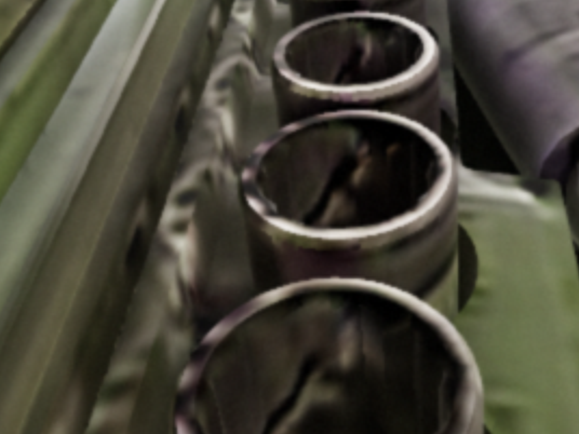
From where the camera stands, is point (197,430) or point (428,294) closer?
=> point (197,430)
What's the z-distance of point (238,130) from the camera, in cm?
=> approx. 12.8 cm
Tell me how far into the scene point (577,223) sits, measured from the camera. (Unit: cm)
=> approx. 11.1 cm
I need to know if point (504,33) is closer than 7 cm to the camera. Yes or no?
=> no
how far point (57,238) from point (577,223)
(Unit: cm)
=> approx. 6.5 cm
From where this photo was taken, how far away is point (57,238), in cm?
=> approx. 9.2 cm
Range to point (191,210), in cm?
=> approx. 10.5 cm
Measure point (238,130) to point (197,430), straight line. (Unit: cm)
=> approx. 6.4 cm
